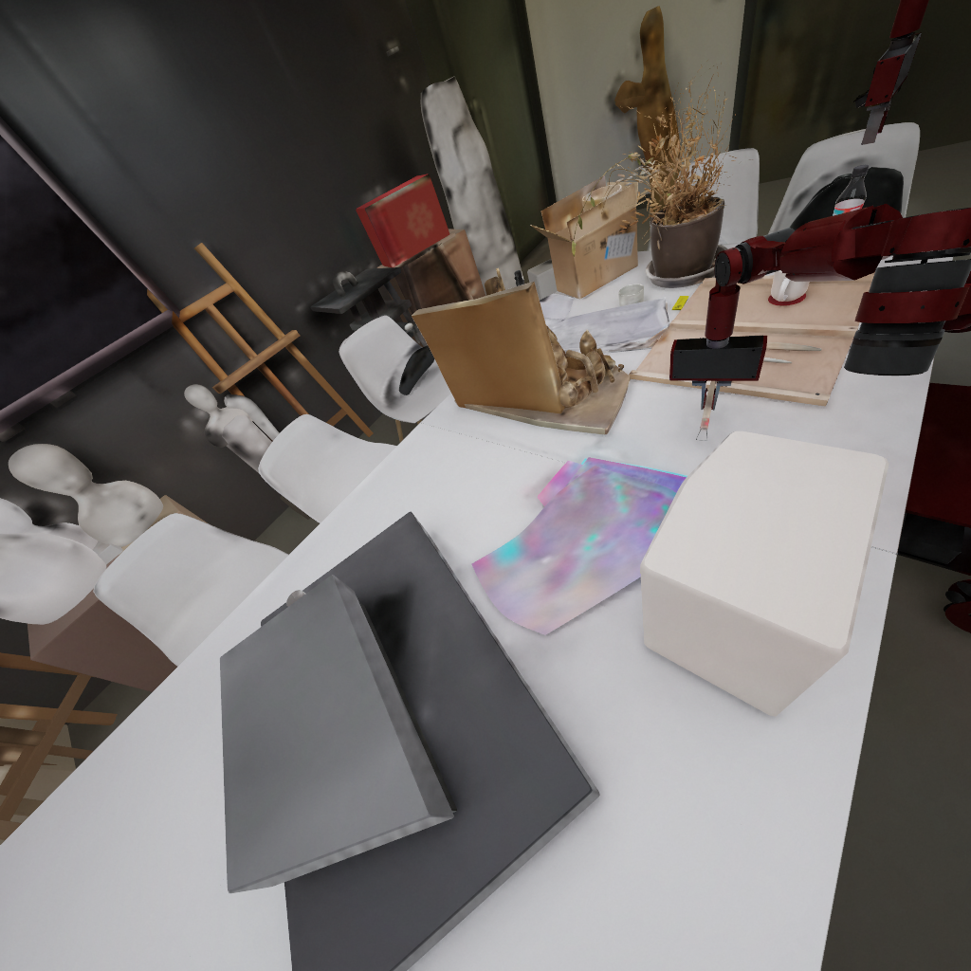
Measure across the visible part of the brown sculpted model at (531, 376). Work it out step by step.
Real span: about 49.2 cm
Endpoints: (451, 303), (594, 433)
Span in the image = sqrt((594 - 451)^2 + (433 - 303)^2) = 193 px
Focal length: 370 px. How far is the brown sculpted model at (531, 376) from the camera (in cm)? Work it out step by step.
Distance = focal length * real span / span in the image = 370 * 49.2 / 193 = 94.3 cm
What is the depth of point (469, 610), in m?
0.67
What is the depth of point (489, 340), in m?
0.97
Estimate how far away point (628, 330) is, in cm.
122.6
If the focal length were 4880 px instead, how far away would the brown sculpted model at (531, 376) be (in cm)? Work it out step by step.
Distance = focal length * real span / span in the image = 4880 * 49.2 / 193 = 1244.0 cm
